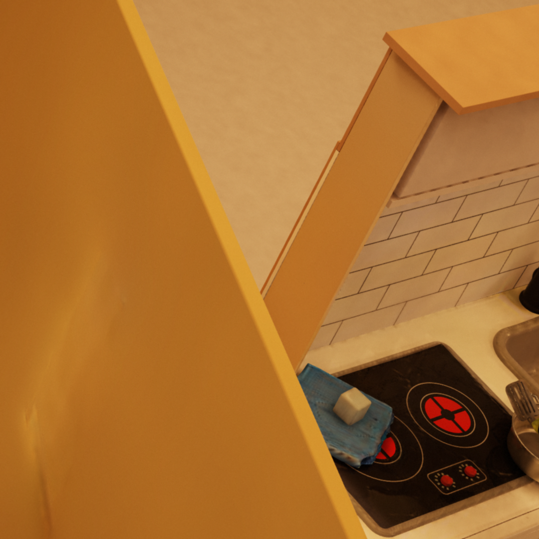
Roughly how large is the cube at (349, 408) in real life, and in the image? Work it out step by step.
Real span ≈ 3.2 cm
Opposite edges: (340, 418), (362, 394)
Span in the image = √((362 - 340)² + (418 - 394)²) = 33 px
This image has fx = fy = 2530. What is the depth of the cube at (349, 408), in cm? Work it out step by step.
Depth = focal length × real span / span in the image = 2530 × 3.2 / 33 = 245.3 cm
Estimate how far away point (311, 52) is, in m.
4.333
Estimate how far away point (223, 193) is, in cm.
392.2
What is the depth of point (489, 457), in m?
2.546
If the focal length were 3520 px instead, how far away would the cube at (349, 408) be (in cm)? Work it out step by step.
Depth = focal length × real span / span in the image = 3520 × 3.2 / 33 = 341.3 cm
